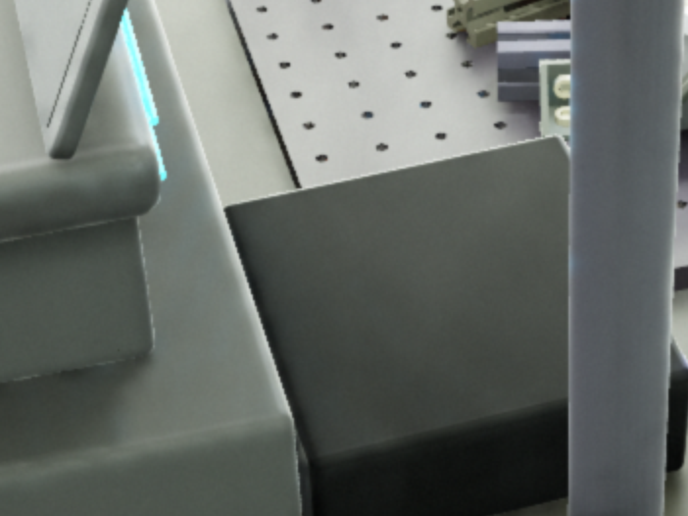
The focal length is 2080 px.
Question: Say the depth of pixel x=63, y=454.
Answer: Approx. 61.7 centimetres.

Question: what is distance of pixel x=626, y=454 to the camera
Answer: Approx. 58.2 centimetres.

Question: Of pixel x=36, y=411 and pixel x=349, y=4, which sits deeper in the scene?
Answer: Pixel x=349, y=4.

Question: what depth is pixel x=583, y=340 at
Answer: Approx. 56.4 centimetres.

Question: Any idea how far pixel x=63, y=454 is from pixel x=626, y=454?
Answer: Approx. 16.6 centimetres.

Question: Between pixel x=681, y=242 and pixel x=502, y=454, which is at greater depth?
Answer: Pixel x=681, y=242.

